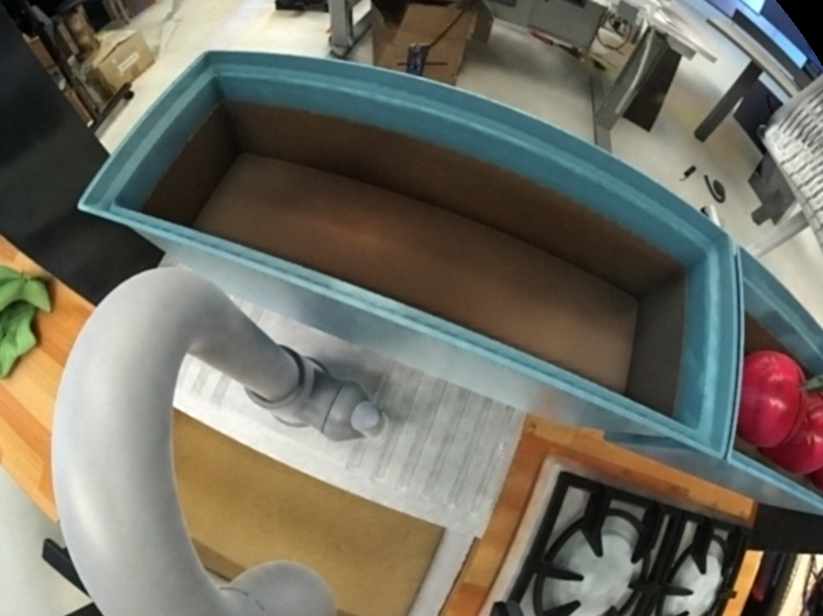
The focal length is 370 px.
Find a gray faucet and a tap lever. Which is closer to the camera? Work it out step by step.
Gray faucet: pixel (116, 522), depth ≈ 3.6 cm
Tap lever: pixel (340, 424), depth ≈ 19.1 cm
Comparison: 3.6 < 19.1
Answer: gray faucet
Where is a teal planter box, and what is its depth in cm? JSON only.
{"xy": [307, 216], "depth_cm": 17.2}
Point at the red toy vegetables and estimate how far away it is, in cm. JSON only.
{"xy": [770, 386], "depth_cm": 9.4}
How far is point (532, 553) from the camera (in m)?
0.20
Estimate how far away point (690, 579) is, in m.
0.19
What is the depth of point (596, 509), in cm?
20.4
